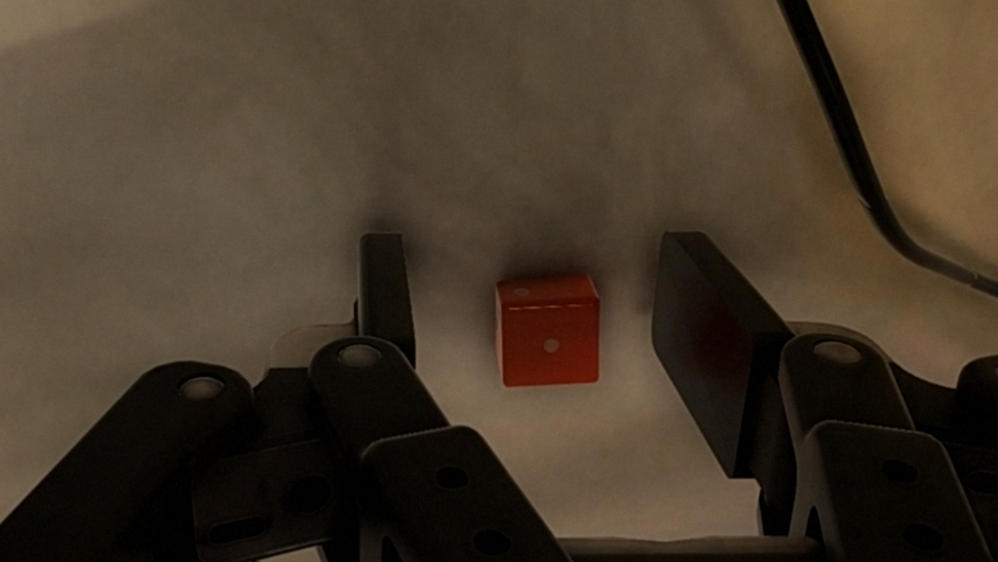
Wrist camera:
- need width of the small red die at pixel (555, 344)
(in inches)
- Probably around 0.7 in.
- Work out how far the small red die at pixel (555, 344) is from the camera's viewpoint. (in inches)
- Approximately 6.6 in.
